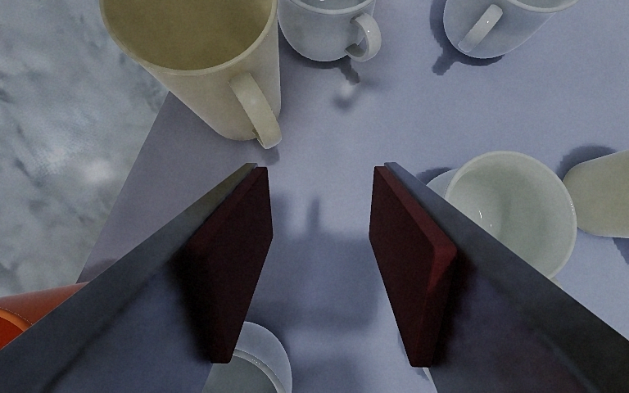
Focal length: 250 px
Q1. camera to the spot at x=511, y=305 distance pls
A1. The camera depth at the spot at x=511, y=305 is 0.023 m.

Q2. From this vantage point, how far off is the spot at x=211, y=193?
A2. From the viewpoint of this photo, the spot at x=211, y=193 is 0.050 m away.

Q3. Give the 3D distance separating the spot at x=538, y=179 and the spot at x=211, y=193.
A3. Measured point to point, the spot at x=538, y=179 and the spot at x=211, y=193 are 0.201 m apart.

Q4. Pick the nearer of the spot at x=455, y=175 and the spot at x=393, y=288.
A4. Of the two, the spot at x=455, y=175 and the spot at x=393, y=288, the one nearest the camera is the spot at x=393, y=288.

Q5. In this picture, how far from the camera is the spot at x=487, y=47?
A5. Seen from the camera, the spot at x=487, y=47 lies at a depth of 0.212 m.

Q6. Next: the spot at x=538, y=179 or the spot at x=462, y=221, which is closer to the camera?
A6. Checking the spot at x=538, y=179 against the spot at x=462, y=221, the one with less depth is the spot at x=462, y=221.

